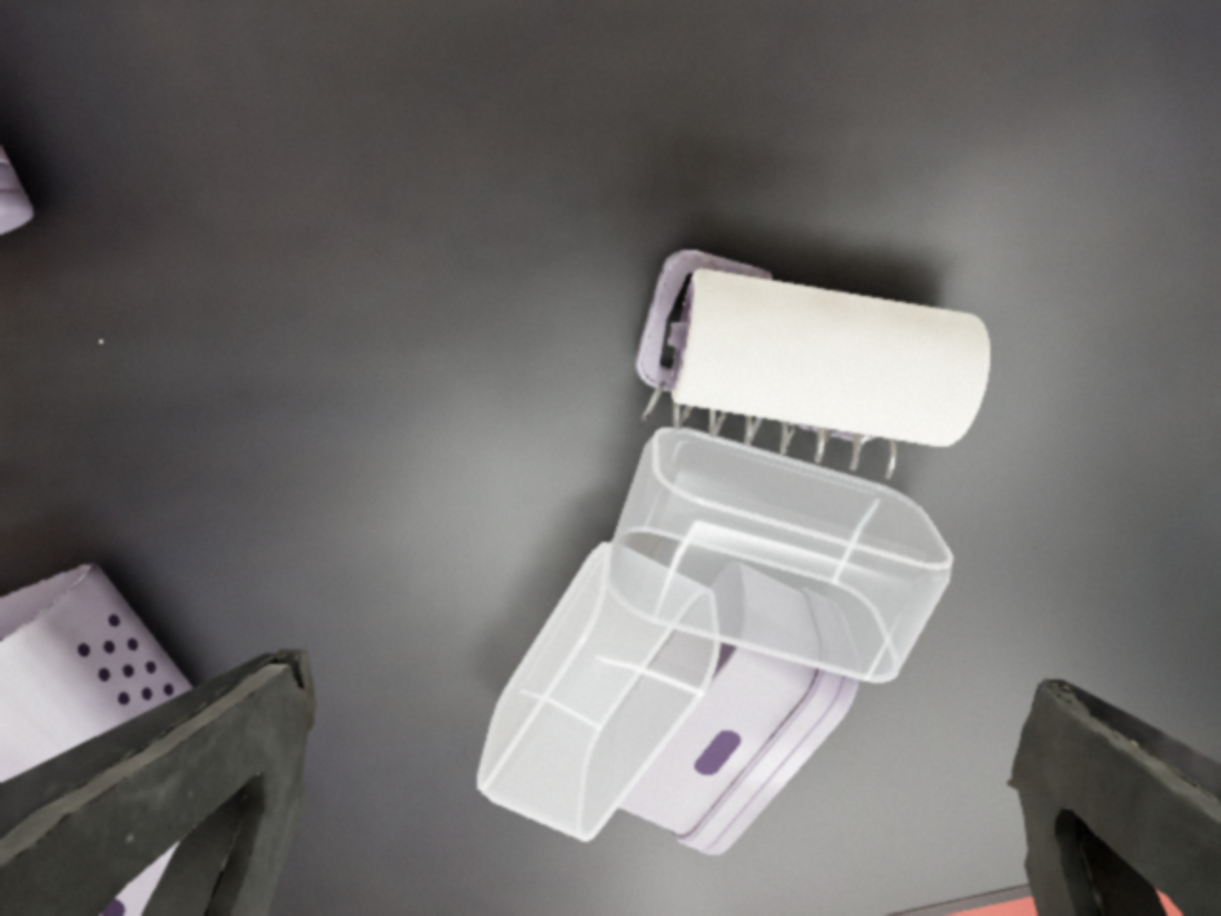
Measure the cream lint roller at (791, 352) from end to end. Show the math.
True span ≈ 6.6 cm
Opposite edges: (670, 332), (986, 385)
Span in pixels = √((986 - 670)² + (385 - 332)²) = 320 px
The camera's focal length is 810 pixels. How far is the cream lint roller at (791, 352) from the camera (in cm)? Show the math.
Distance = focal length × true span / span in pixels = 810 × 6.6 / 320 = 16.7 cm
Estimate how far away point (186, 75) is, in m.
0.179
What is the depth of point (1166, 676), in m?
0.233
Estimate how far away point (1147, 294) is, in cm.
18.9
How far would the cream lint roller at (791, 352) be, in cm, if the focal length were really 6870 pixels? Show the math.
Distance = focal length × true span / span in pixels = 6870 × 6.6 / 320 = 141.7 cm
